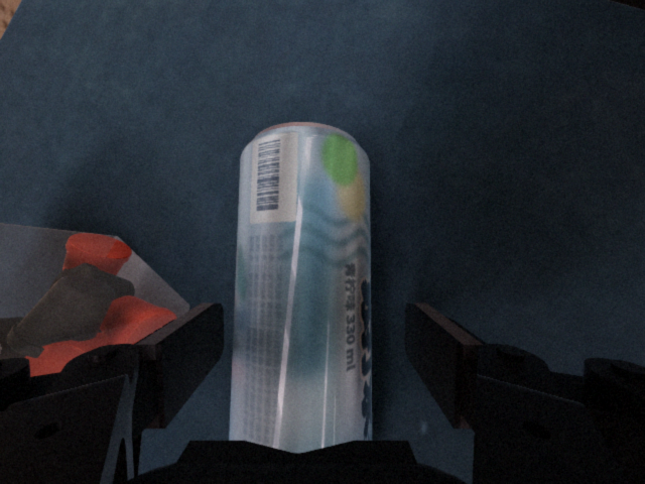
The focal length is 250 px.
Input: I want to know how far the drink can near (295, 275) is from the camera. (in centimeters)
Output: 8.0
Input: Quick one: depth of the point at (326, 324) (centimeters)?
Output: 8.0
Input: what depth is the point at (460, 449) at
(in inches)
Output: 4.5
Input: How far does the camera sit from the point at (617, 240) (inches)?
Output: 4.3
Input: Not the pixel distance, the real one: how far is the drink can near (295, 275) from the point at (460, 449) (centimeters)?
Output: 11.6
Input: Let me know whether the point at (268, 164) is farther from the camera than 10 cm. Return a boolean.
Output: False
